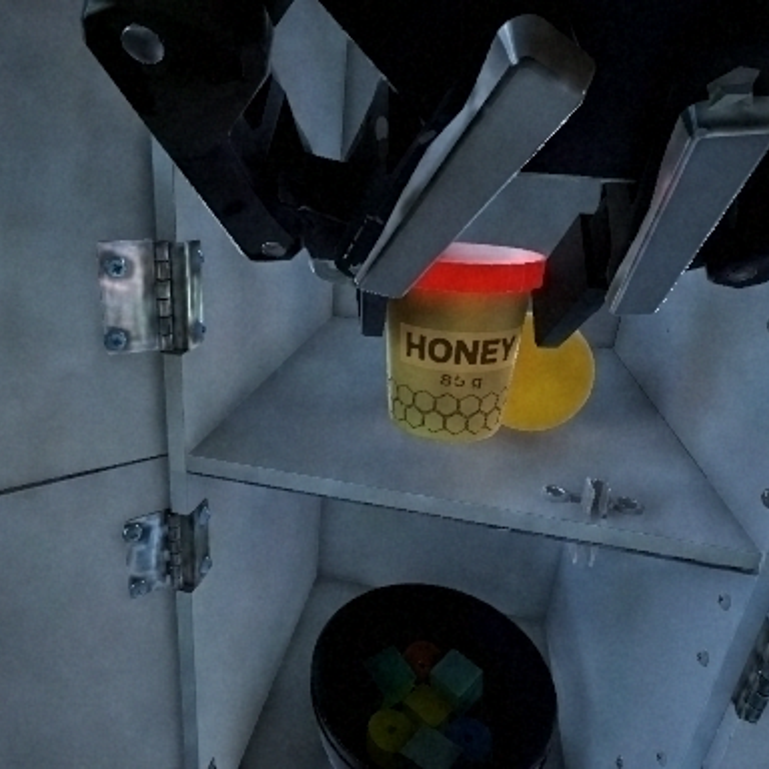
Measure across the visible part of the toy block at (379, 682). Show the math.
Actual span ≈ 4.5 cm
Edge pixels: (362, 693), (408, 664)
Apparent span = √((408 − 362)² + (693 − 664)²) = 54 px
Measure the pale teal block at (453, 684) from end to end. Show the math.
Actual span ≈ 3.7 cm
Edge pixels: (440, 698), (474, 664)
Apparent span = √((474 − 440)² + (698 − 664)²) = 48 px
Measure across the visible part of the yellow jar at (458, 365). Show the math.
Actual span ≈ 3.8 cm
Edge pixels: (386, 363), (514, 367)
Apparent span = √((514 − 386)² + (367 − 363)²) = 128 px
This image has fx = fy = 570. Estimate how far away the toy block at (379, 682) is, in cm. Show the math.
Distance from the camera = focal length × actual span ÷ apparent span = 570 × 4.5 ÷ 54 = 47.5 cm
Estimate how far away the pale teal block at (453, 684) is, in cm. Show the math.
Distance from the camera = focal length × actual span ÷ apparent span = 570 × 3.7 ÷ 48 = 43.9 cm
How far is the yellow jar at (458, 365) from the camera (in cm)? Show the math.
Distance from the camera = focal length × actual span ÷ apparent span = 570 × 3.8 ÷ 128 = 16.9 cm
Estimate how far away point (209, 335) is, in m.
0.267
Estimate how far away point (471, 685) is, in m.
0.435
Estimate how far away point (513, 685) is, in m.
0.447
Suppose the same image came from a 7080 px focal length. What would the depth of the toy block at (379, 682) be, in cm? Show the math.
Distance from the camera = focal length × actual span ÷ apparent span = 7080 × 4.5 ÷ 54 = 590.0 cm
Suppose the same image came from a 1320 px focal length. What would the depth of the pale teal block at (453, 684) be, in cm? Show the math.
Distance from the camera = focal length × actual span ÷ apparent span = 1320 × 3.7 ÷ 48 = 101.8 cm
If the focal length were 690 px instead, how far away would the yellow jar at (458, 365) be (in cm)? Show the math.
Distance from the camera = focal length × actual span ÷ apparent span = 690 × 3.8 ÷ 128 = 20.5 cm
